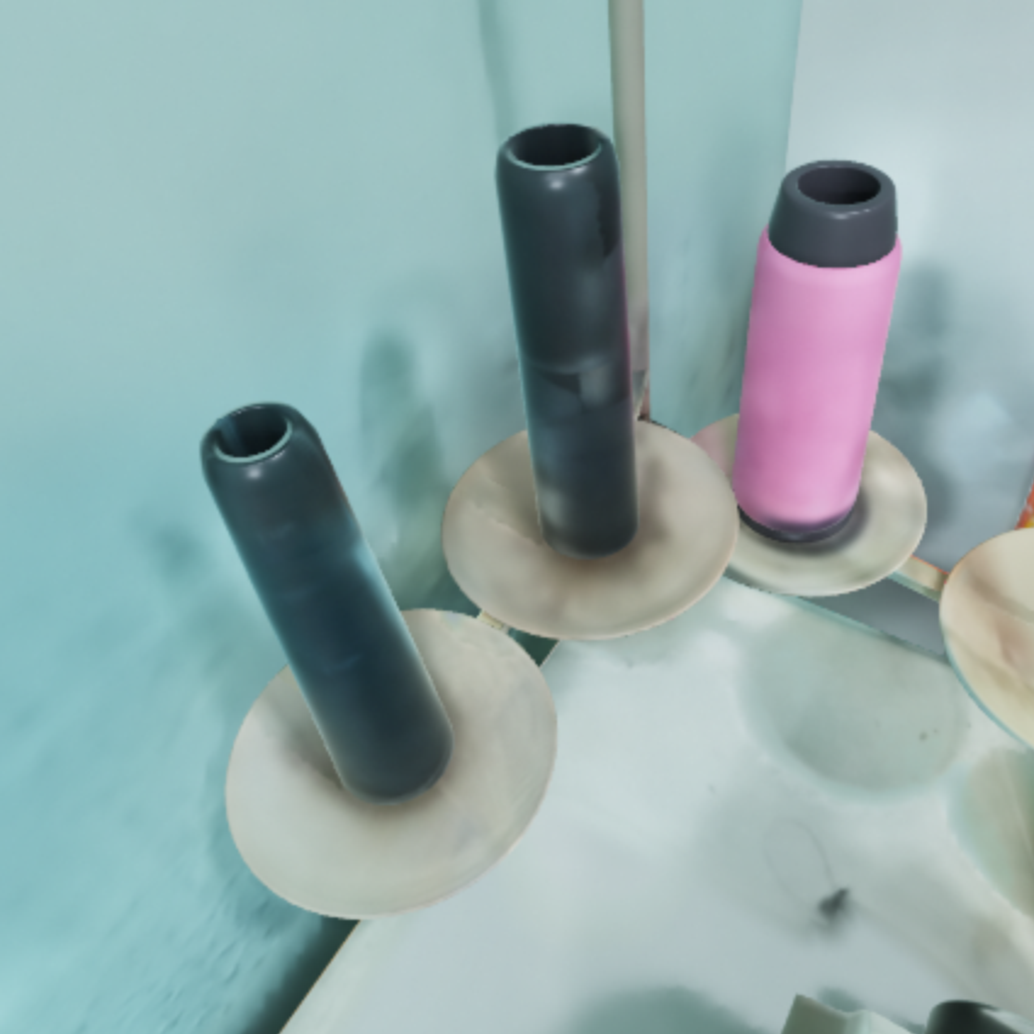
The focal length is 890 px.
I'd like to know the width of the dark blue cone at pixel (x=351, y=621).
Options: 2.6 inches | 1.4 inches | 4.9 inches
1.4 inches
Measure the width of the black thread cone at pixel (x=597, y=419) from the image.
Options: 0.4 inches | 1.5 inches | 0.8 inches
1.5 inches
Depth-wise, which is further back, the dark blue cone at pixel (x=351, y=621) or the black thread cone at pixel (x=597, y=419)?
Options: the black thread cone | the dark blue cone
the black thread cone
